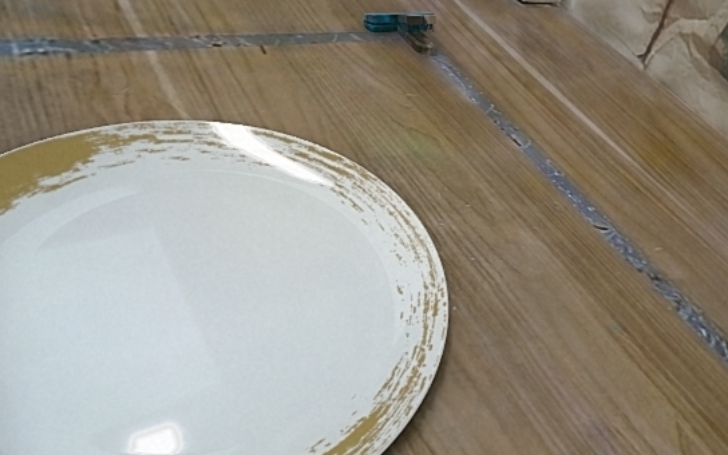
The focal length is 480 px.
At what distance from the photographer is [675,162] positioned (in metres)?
0.43

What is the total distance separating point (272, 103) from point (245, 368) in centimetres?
23.2

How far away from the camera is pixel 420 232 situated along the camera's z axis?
310 millimetres

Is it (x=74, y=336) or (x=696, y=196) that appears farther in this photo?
(x=696, y=196)

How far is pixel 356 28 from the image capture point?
1.724ft

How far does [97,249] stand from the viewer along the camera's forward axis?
29.9cm

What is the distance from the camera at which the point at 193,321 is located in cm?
27.0

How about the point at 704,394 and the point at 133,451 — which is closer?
the point at 133,451

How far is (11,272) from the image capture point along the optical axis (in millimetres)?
285

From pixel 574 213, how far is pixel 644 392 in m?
0.16

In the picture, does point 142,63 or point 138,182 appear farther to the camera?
point 142,63

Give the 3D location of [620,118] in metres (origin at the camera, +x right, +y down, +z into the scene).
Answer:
(0.275, -0.116, 0.480)

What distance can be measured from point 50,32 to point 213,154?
0.595 ft

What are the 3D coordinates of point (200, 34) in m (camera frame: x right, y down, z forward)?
(-0.124, -0.156, 0.474)

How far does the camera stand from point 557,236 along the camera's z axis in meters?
0.34

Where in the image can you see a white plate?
[260,315]

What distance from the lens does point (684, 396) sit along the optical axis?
252 mm

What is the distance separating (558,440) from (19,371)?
0.832ft
